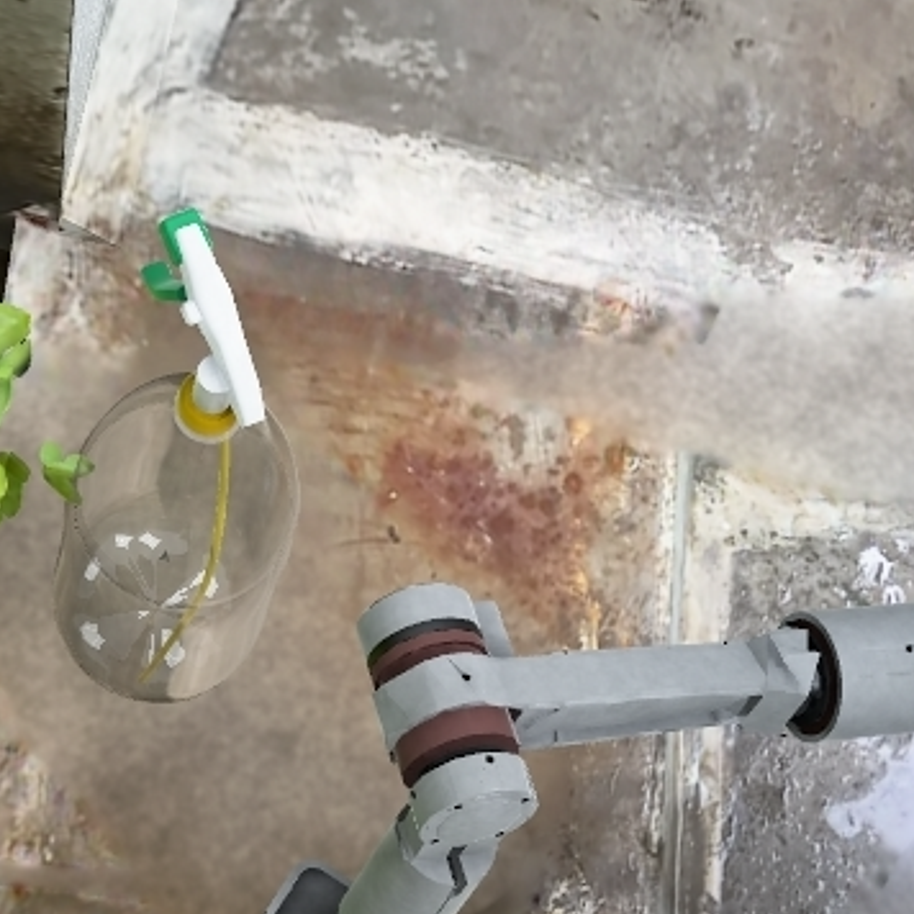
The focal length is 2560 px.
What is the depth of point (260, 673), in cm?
148.0
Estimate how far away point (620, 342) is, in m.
1.573
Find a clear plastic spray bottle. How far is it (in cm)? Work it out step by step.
Position in the image: (160, 550)
Edges: (64, 507), (282, 572)
Size in pixels = √((282 - 64)² + (572 - 507)²) = 227 px
Physical size ≈ 11.4 cm
Distance = focal length × physical size / size in pixels = 2560 × 11.4 / 227 = 128.6 cm
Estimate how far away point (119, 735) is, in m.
1.459
